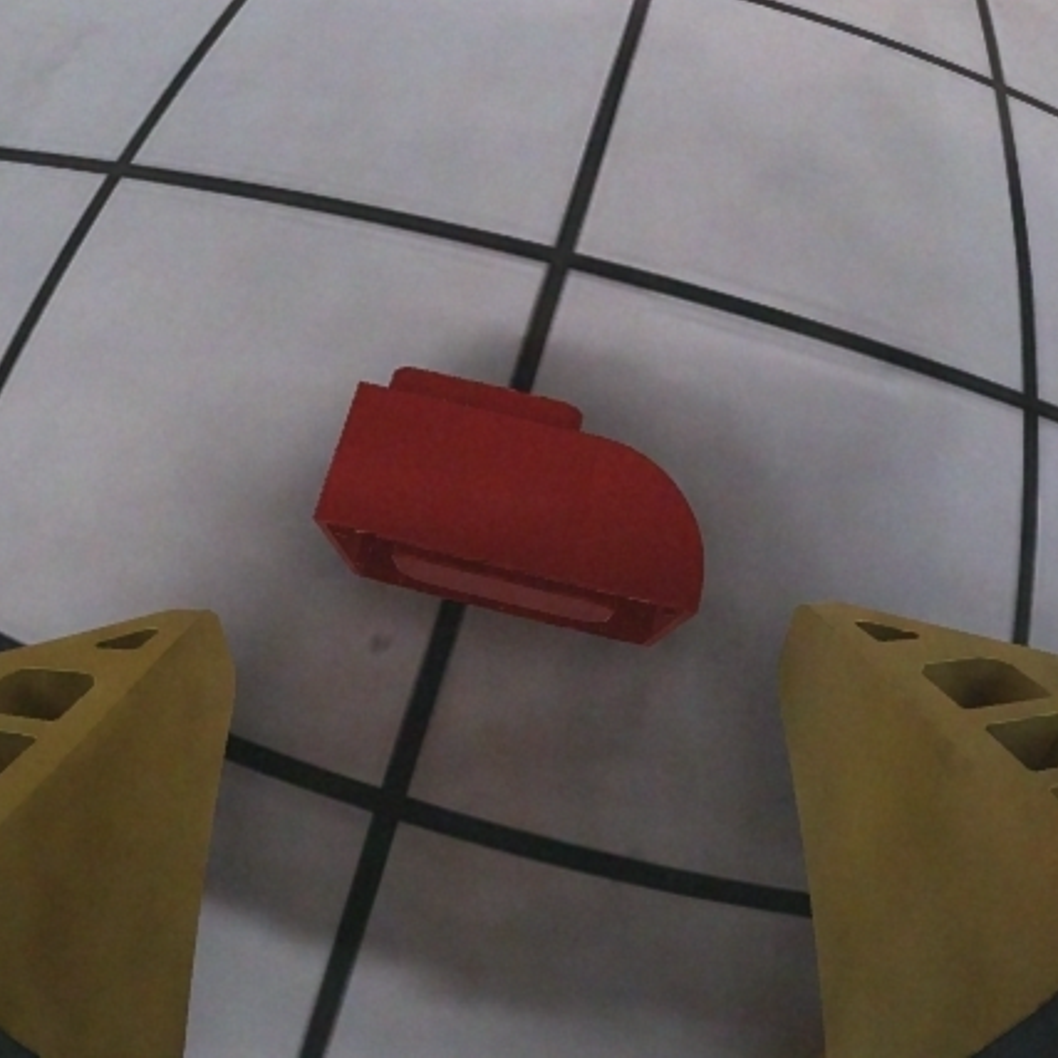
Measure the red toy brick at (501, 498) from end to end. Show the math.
True span ≈ 4.7 cm
Endpoints: (332, 456), (703, 549)
Apparent span = √((703 - 332)² + (549 - 456)²) = 382 px
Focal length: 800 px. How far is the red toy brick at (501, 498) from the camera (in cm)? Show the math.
Depth = focal length · true span / apparent span = 800 · 4.7 / 382 = 9.8 cm
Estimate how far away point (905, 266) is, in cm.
14.8
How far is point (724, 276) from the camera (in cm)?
14.6
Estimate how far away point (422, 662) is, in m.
0.12
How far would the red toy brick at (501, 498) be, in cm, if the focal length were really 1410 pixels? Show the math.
Depth = focal length · true span / apparent span = 1410 · 4.7 / 382 = 17.3 cm
